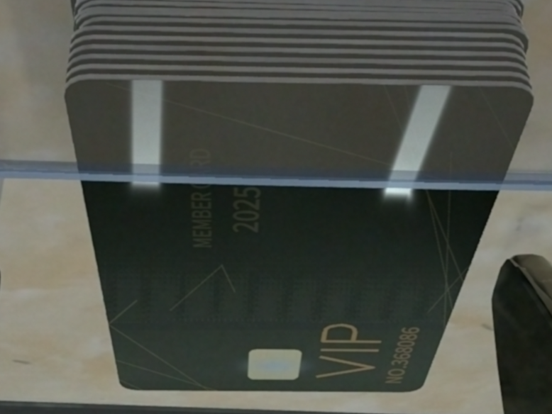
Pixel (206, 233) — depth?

0.142m

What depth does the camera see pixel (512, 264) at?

0.140m

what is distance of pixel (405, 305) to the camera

0.160m

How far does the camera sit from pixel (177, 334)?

0.167m

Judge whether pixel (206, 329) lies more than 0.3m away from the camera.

no

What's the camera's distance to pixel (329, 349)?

0.173m

